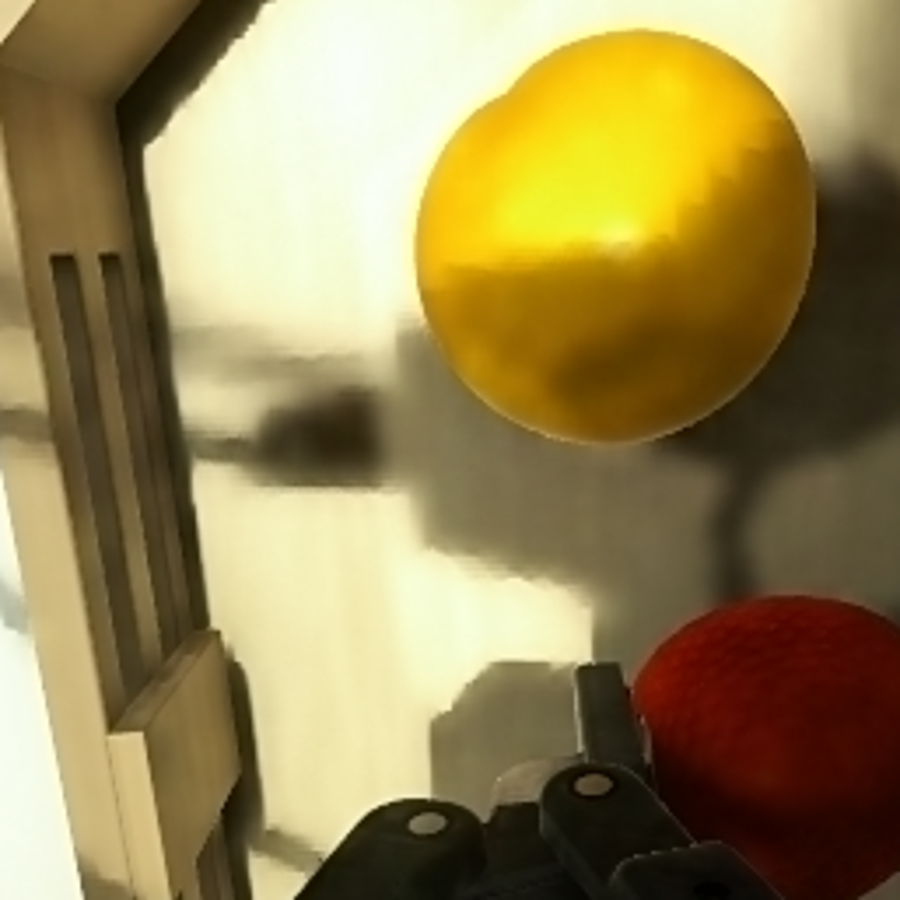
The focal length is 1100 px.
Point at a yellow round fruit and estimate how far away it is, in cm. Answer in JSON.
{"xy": [684, 166], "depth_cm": 14.2}
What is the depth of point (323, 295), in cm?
19.6
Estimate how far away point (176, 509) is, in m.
0.205
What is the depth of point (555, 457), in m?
0.205
